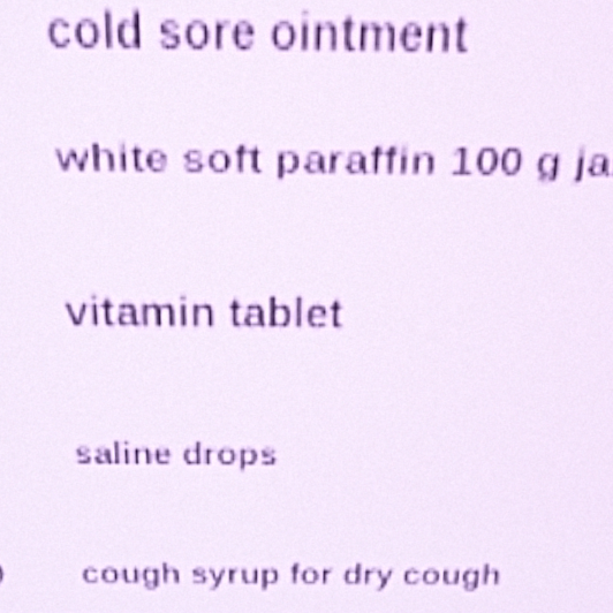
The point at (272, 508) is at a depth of 8.5 cm.
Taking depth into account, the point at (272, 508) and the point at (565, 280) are 2.5 cm apart.
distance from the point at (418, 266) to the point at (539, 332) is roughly 0.9 cm
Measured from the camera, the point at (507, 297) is 7.8 cm away.
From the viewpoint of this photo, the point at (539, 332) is 7.9 cm away.
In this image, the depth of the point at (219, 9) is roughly 6.9 cm.
